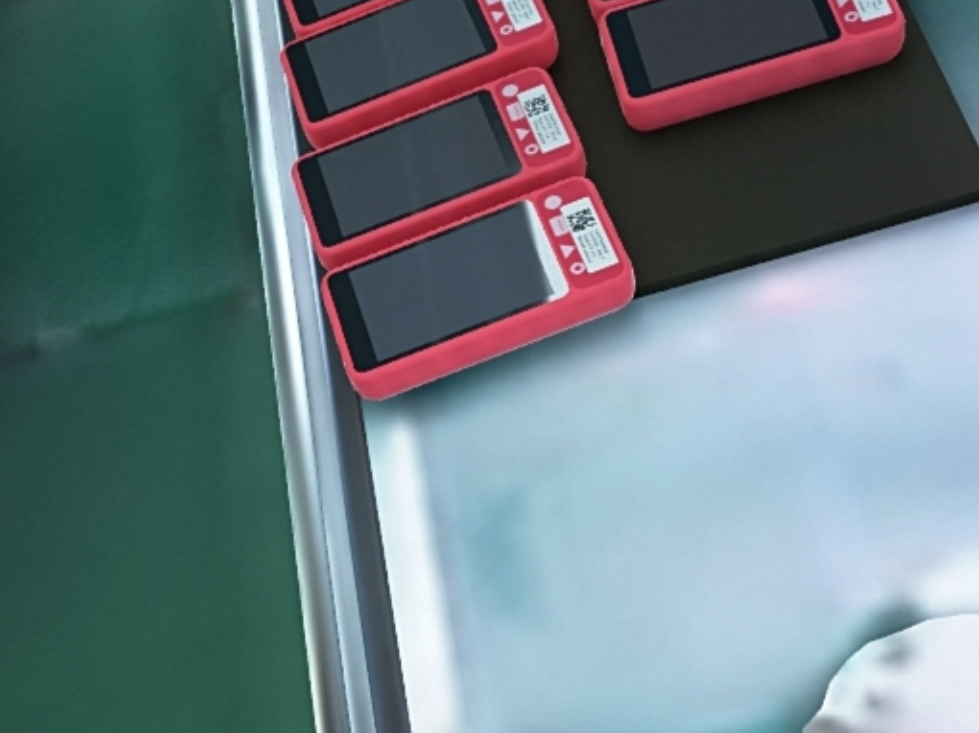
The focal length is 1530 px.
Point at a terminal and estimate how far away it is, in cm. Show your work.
Location: (423, 317)
Opposite edges: (338, 341), (617, 234)
Size in the image = √((617 - 338)² + (341 - 234)²) = 299 px
True size ≈ 12.0 cm
Depth = focal length × true size / size in the image = 1530 × 12.0 / 299 = 61.4 cm
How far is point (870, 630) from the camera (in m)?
0.537
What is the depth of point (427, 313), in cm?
61.6
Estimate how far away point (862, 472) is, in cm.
56.8
